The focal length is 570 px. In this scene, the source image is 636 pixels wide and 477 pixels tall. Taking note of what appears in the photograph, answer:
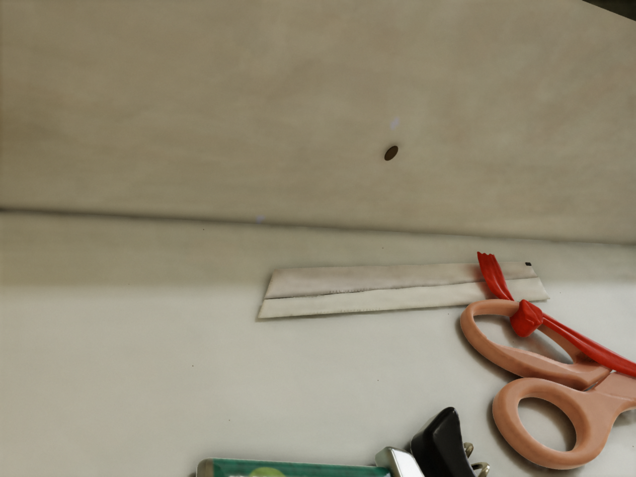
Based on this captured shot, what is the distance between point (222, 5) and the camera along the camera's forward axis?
18.2 centimetres

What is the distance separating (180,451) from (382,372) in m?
0.093

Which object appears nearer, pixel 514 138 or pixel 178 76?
pixel 178 76

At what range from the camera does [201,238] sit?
0.251m

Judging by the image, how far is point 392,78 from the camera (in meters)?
0.227

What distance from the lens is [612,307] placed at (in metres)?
0.354

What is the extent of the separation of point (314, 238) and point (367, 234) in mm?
34

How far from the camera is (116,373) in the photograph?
0.194 meters

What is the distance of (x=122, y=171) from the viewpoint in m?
0.222

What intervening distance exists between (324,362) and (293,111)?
0.102 m

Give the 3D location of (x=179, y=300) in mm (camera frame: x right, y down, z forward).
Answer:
(-55, 25, 225)

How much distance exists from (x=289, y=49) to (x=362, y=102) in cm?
4.3

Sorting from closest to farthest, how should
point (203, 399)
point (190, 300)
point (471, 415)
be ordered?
point (203, 399) < point (190, 300) < point (471, 415)

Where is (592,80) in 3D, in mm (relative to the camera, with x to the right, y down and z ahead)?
(128, -74, 266)

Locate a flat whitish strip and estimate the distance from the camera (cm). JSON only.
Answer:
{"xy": [368, 281], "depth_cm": 27.1}

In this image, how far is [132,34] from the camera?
18.0 cm

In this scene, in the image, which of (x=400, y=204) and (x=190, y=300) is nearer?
(x=190, y=300)

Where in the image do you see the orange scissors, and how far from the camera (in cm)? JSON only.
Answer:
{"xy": [552, 377], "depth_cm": 27.0}

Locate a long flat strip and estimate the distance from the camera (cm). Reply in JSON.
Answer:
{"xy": [308, 303], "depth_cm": 24.6}

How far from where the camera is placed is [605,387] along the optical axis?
0.275 meters
